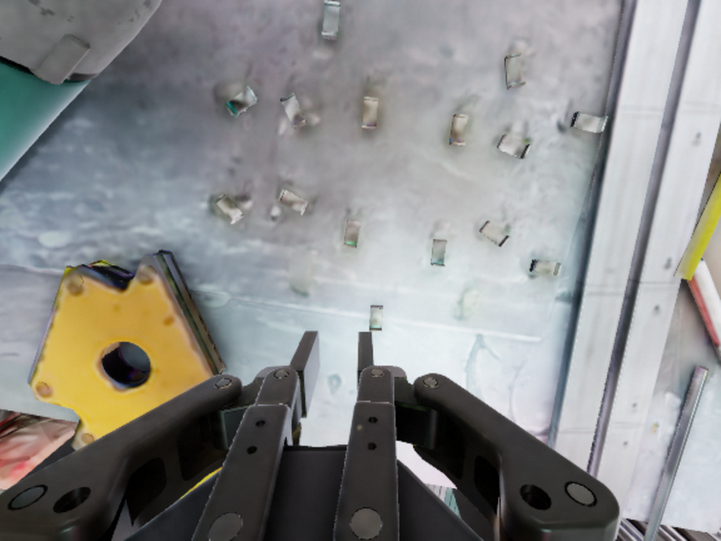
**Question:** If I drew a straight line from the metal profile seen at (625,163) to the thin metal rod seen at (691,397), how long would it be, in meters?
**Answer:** Straight line: 0.173m.

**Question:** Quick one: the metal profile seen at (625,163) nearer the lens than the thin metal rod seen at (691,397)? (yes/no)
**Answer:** yes

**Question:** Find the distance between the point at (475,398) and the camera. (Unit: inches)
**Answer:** 3.9in.

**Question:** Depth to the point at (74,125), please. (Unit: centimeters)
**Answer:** The point at (74,125) sits about 17.8cm away.

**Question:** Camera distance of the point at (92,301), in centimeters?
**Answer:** 18.5cm.

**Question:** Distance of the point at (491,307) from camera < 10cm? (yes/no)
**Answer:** no

